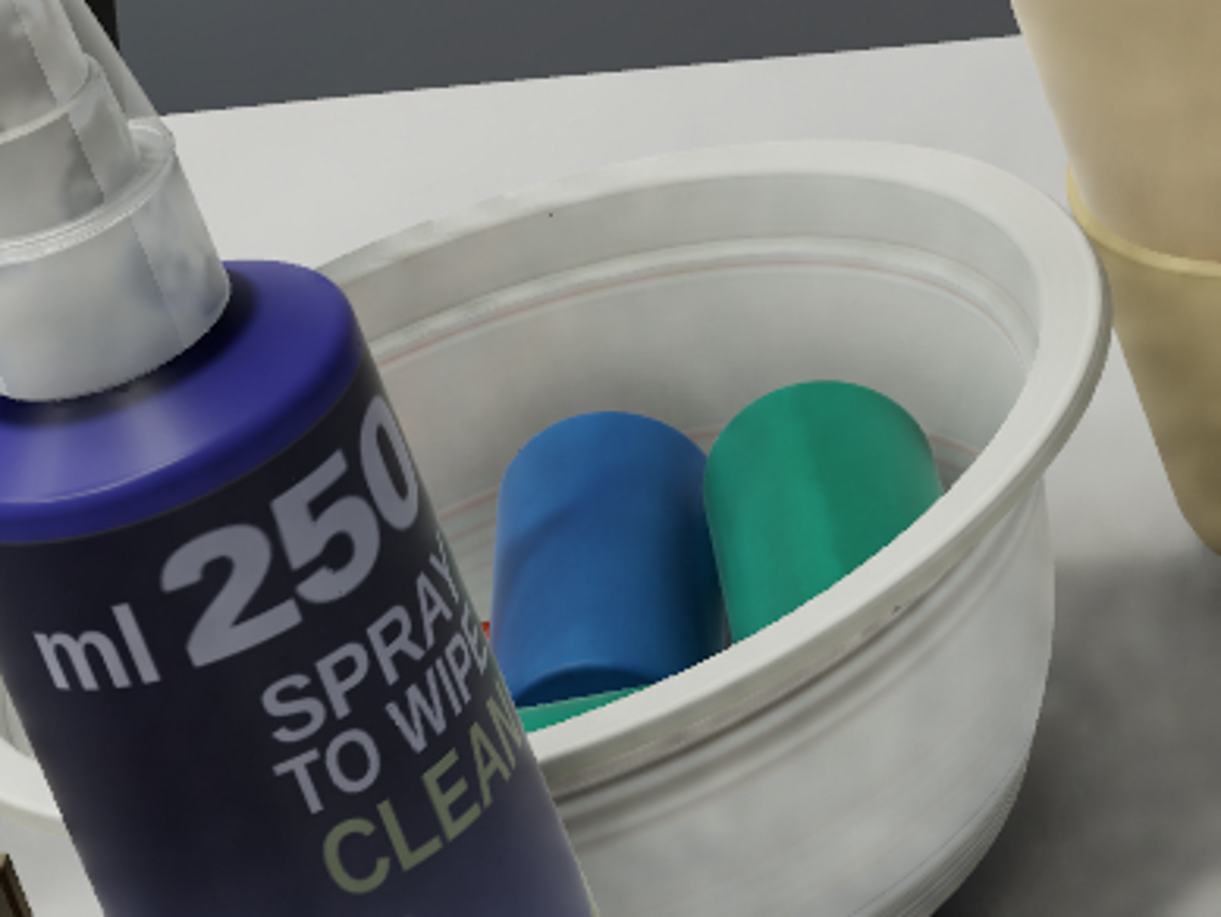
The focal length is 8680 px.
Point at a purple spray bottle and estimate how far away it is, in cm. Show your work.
Position in the image: (224, 472)
Endpoints: (3, 682), (432, 507)
Span in pixels = √((432 − 3)² + (682 − 507)²) = 463 px
Actual span ≈ 5.0 cm
Depth = focal length × actual span / span in pixels = 8680 × 5.0 / 463 = 93.7 cm
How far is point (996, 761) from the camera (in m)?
1.04
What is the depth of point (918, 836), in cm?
103.2
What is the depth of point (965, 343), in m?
1.08
